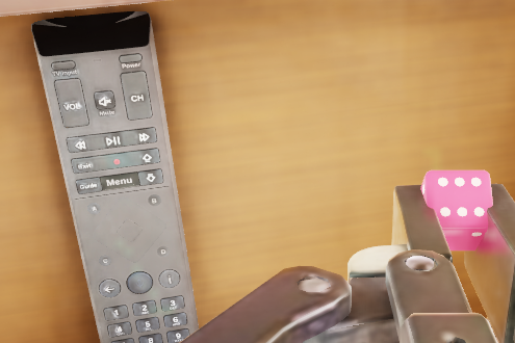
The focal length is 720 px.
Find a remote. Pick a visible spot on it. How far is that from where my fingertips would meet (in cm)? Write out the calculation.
Where the fingertips would meet: pixel (444, 222), depth ≈ 16.7 cm
Remote: pixel (116, 180), depth ≈ 30.3 cm
Forward = object depth - fingertip depth = 30.3 - 16.7 = 13.6 cm
Right of the fingertips ≈ -11.2 cm
Down from the fingertips ≈ -2.3 cm
Straight-line distance = sqrt(forward^2 + right^2 + down^2) = sqrt(13.6^2 + (-11.2)^2 + (-2.3)^2) = 17.8 cm
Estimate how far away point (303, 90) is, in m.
0.32
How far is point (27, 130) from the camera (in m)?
0.30
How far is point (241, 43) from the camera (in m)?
0.31
